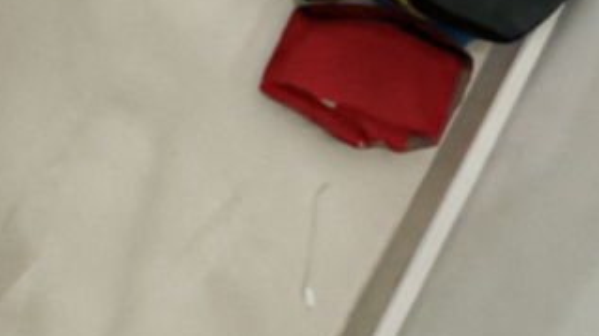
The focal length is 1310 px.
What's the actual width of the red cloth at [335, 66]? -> 163 mm
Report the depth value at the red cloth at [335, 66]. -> Roughly 1114 mm from the viewpoint.
